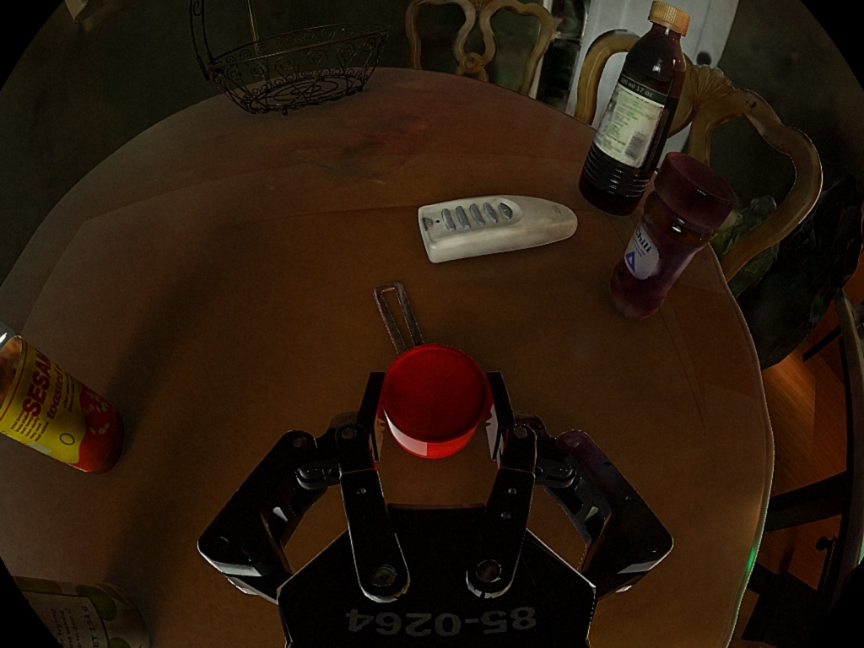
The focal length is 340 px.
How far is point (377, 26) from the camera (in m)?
1.274
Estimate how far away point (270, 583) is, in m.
0.067
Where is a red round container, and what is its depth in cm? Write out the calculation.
Location: (434, 409)
Edges: (385, 372), (478, 364)
Span in the image = sqrt((478 - 385)**2 + (372 - 364)**2) = 93 px
Real span ~ 4.4 cm
Distance from the camera = focal length * real span / span in the image = 340 * 4.4 / 93 = 16.1 cm
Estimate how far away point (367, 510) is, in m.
0.081
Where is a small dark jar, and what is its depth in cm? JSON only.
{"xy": [637, 273], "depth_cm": 19.1}
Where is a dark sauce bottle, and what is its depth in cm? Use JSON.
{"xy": [635, 98], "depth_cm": 19.5}
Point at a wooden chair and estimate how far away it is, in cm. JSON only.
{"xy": [697, 101], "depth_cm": 33.2}
